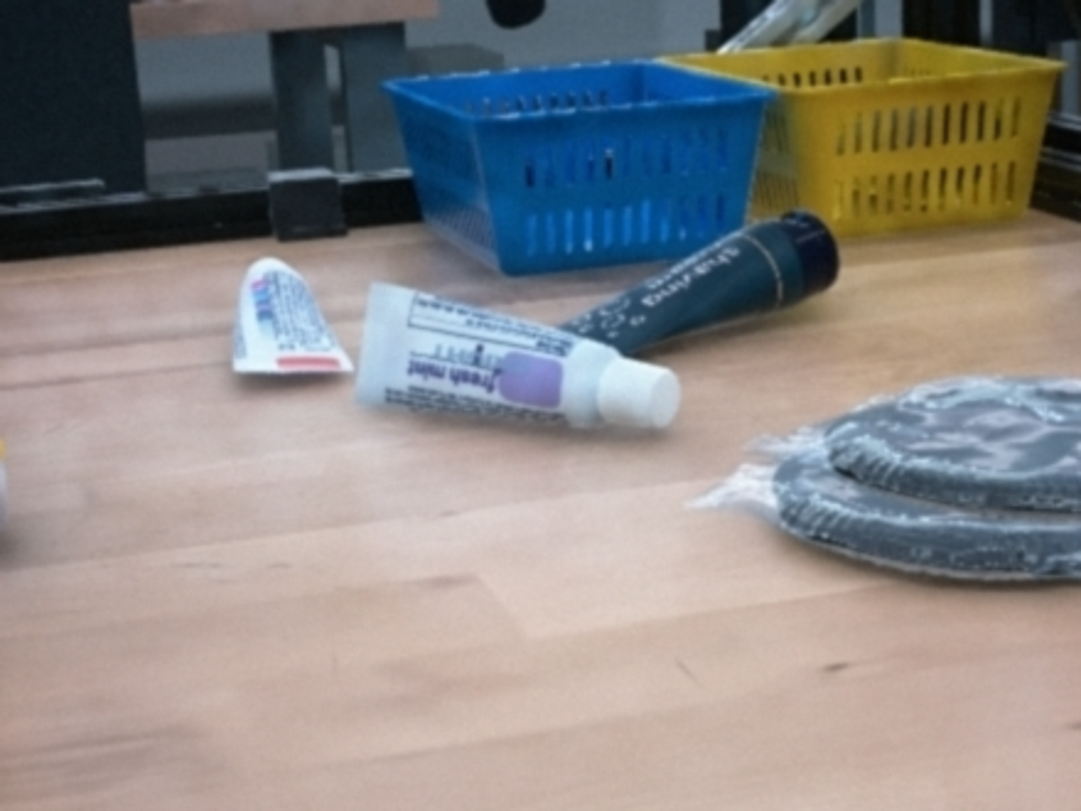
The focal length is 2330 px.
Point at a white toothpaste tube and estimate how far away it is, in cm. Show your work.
Pixel: (394, 367)
Edge pixels: (481, 414), (496, 314)
Size in pixels = √((496 - 481)² + (414 - 314)²) = 101 px
True size ≈ 2.7 cm
Depth = focal length · true size / size in pixels = 2330 · 2.7 / 101 = 62.3 cm
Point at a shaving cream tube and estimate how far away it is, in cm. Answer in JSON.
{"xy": [630, 323], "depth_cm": 69.5}
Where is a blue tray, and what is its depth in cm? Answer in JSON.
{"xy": [659, 192], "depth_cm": 81.8}
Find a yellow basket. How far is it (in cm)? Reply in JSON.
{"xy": [809, 121], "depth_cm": 83.0}
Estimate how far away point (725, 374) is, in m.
0.66
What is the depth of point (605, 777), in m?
0.39
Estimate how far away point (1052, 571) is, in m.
0.47
